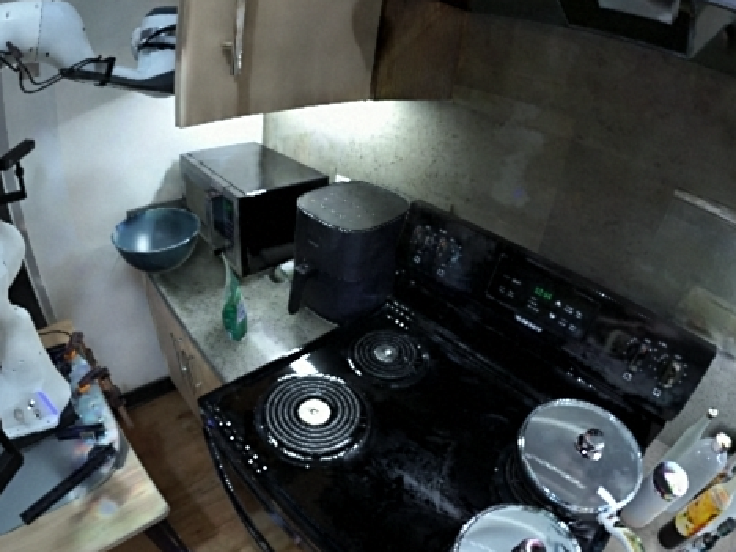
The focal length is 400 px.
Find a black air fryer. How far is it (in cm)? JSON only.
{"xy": [342, 225], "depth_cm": 92.2}
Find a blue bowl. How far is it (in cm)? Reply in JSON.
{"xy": [159, 231], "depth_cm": 122.6}
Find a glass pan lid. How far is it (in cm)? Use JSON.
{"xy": [599, 461], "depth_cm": 56.4}
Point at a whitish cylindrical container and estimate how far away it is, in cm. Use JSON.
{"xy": [647, 508], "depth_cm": 53.0}
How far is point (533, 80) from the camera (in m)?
0.774
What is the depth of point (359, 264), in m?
0.951
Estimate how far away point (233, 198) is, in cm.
101.9
